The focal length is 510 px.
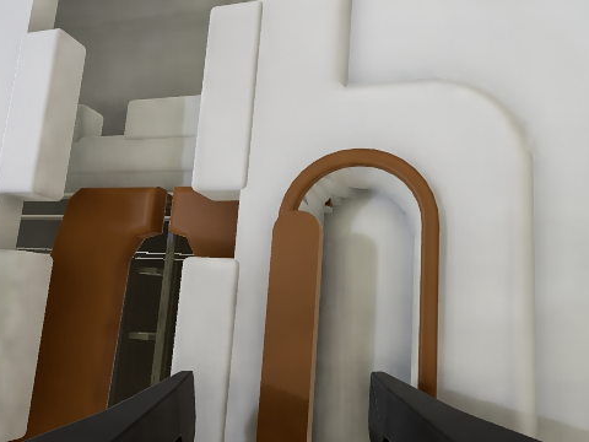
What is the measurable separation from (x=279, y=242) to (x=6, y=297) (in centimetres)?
8.7

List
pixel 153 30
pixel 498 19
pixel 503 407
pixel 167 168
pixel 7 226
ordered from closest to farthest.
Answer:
pixel 503 407 → pixel 498 19 → pixel 7 226 → pixel 167 168 → pixel 153 30

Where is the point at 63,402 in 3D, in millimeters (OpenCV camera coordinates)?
(-78, 61, 170)

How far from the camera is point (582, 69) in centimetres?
11.9

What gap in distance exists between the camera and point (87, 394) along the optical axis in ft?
0.550

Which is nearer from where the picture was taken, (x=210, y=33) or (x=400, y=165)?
(x=400, y=165)

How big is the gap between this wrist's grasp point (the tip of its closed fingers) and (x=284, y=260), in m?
0.031

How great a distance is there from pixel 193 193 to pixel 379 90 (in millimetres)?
74

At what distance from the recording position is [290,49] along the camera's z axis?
0.453 feet

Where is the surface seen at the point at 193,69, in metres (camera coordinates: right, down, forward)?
(-0.045, -0.067, 0.224)

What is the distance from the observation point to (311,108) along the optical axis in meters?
0.133

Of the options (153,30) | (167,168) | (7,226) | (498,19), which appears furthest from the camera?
(153,30)

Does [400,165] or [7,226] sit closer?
[400,165]

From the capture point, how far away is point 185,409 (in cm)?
10.1

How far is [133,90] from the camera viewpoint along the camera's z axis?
0.232 meters

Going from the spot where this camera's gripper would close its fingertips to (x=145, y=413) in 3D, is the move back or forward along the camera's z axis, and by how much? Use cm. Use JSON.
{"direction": "back", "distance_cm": 3.7}

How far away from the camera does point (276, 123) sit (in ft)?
0.443

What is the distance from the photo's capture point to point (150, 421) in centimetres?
7.6

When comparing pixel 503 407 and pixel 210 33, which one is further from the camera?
pixel 210 33

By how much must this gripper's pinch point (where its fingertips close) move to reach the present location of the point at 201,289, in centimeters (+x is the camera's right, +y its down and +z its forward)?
(-2.1, -2.1, 1.9)

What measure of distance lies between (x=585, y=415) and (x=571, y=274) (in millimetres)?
29

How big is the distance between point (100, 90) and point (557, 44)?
0.194 m

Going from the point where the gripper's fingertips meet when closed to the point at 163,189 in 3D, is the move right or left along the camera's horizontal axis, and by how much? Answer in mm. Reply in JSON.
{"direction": "left", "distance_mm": 44}

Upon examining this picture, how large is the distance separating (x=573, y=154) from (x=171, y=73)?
0.170m

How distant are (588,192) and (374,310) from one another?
0.182 ft

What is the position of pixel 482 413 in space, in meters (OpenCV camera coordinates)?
(0.039, 0.040, 0.107)

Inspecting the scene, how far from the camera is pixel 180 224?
170mm
